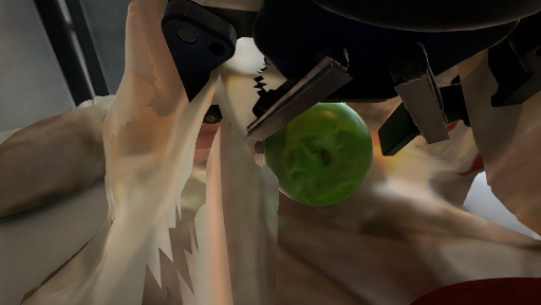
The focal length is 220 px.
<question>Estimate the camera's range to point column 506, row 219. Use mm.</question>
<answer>158 mm</answer>
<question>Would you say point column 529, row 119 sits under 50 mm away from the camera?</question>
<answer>nope</answer>
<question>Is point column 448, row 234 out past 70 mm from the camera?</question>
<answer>yep</answer>
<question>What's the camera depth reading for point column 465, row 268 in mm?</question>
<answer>113 mm</answer>
